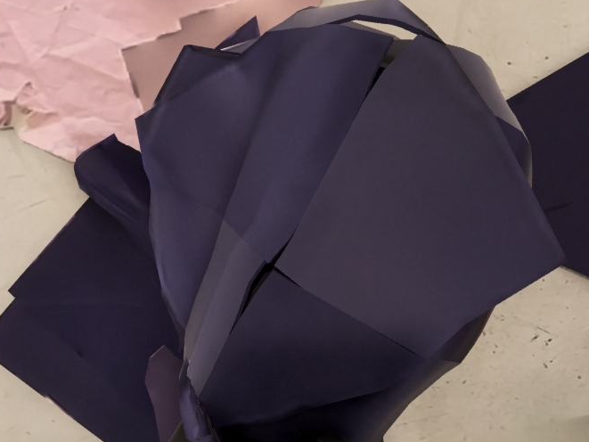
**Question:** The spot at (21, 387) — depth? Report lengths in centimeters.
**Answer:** 15 cm

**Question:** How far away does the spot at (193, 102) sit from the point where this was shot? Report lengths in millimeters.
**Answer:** 106 mm

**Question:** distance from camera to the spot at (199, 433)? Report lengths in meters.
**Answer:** 0.09 m

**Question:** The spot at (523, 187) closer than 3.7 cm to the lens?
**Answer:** no

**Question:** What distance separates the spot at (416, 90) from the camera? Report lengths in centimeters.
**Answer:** 8 cm

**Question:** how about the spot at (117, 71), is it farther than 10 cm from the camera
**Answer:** yes

